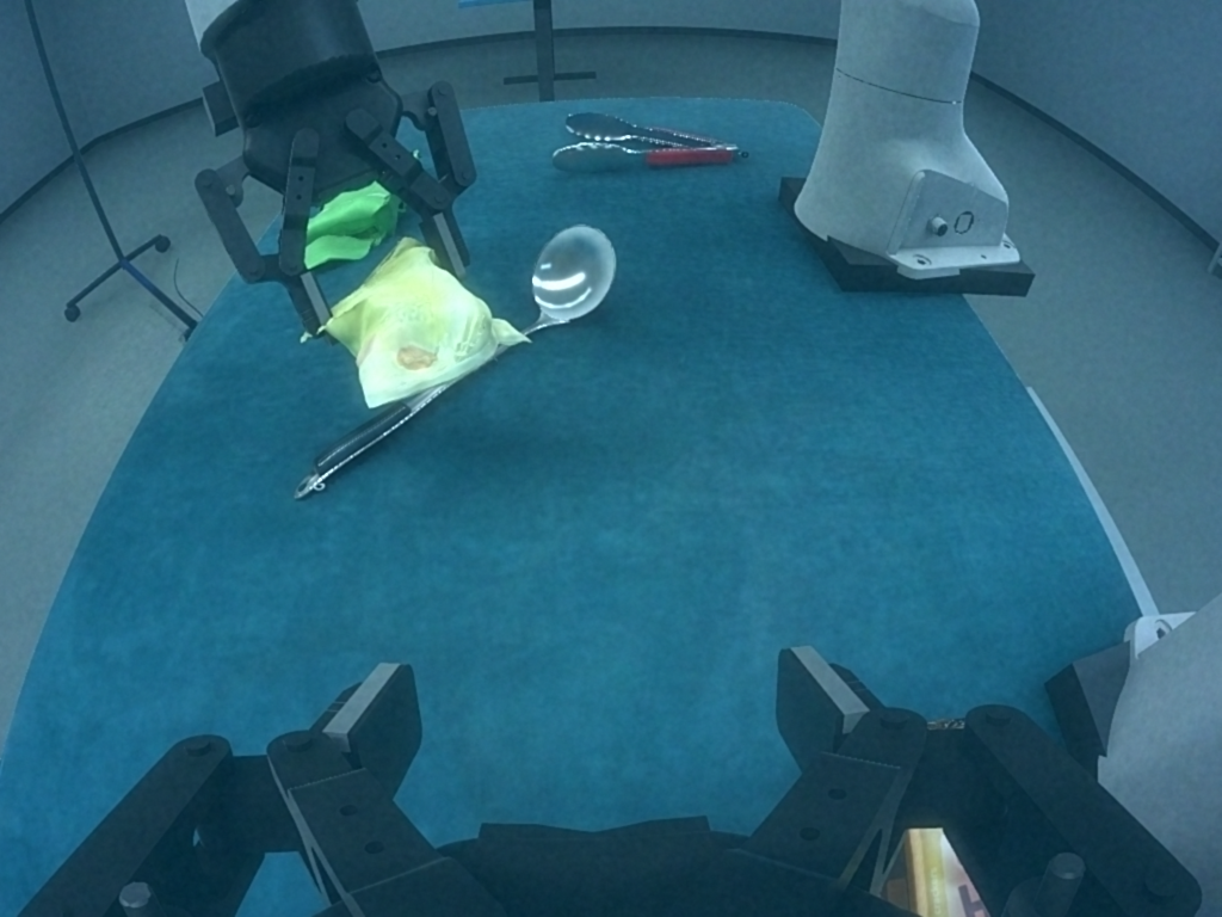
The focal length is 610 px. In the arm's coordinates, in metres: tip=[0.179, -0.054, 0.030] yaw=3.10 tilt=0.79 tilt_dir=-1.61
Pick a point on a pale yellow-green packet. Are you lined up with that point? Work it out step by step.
Pale yellow-green packet: at (395, 307)
Going straight down, the gripper lands at: (606, 780)
Error right in the image ≈ -0.082 m
Error up in the image ≈ 0.162 m
Image right, in the arm's axes = (cos(yaw), sin(yaw)) = (cos(3.10), sin(3.10)) = (-0.999, 0.042)
Image up, in the arm's axes = (-sin(yaw), cos(yaw)) = (-0.042, -0.999)
Move = error right × image right + error up × image up = -0.082 × (-0.999, 0.042) + 0.162 × (-0.042, -0.999) = (0.075, -0.165) m
Goal = tip + move = (0.179, -0.054) + (0.075, -0.165) = (0.254, -0.219) m
Length of the move = √(0.075² + (-0.165)²) = 0.181 m
Lined up (within 0.02 m)? 0.181 ≥ 0.02, so no
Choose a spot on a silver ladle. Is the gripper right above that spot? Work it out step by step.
Silver ladle: at (573, 271)
Going straight down, the gripper lands at: (606, 780)
Error right in the image ≈ -0.012 m
Error up in the image ≈ 0.349 m
Image right, in the arm's axes = (cos(yaw), sin(yaw)) = (cos(3.10), sin(3.10)) = (-0.999, 0.042)
Image up, in the arm's axes = (-sin(yaw), cos(yaw)) = (-0.042, -0.999)
Move = error right × image right + error up × image up = -0.012 × (-0.999, 0.042) + 0.349 × (-0.042, -0.999) = (-0.003, -0.349) m
Goal = tip + move = (0.179, -0.054) + (-0.003, -0.349) = (0.176, -0.403) m
Length of the move = √((-0.003)² + (-0.349)²) = 0.349 m
Lined up (within 0.02 m)? 0.349 ≥ 0.02, so no
